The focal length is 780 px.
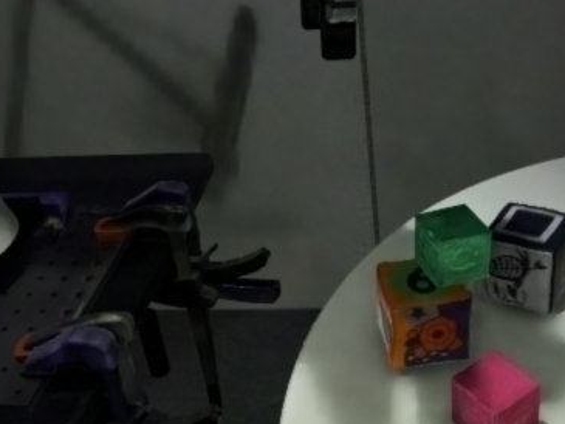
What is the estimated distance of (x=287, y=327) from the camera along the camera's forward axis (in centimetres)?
197.3

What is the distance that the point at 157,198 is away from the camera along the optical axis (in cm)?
84.5

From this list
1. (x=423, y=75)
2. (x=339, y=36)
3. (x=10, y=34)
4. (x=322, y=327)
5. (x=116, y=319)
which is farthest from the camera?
(x=10, y=34)

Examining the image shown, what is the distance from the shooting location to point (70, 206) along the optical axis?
2.936 feet

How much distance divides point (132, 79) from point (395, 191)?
0.641 metres

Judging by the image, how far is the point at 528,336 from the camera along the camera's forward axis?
0.777 meters

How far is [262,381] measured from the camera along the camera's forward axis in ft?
5.984

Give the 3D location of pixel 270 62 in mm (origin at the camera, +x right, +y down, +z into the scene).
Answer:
(-26, -320, 1665)

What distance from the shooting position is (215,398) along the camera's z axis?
3.273ft

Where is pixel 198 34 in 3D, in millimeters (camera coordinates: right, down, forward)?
(-177, -377, 1657)

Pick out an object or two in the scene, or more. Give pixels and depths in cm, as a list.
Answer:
- green block (455,239): 71.0 cm
- pink cube (496,418): 63.8 cm
- orange block (409,321): 72.3 cm

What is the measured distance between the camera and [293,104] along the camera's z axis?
5.608ft

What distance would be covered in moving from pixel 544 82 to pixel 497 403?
3.607 ft

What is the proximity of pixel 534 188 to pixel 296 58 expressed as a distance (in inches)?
30.30

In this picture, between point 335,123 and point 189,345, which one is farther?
point 189,345

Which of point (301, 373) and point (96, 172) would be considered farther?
point (96, 172)

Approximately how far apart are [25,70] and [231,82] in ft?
1.533

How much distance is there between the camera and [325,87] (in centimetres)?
167.5
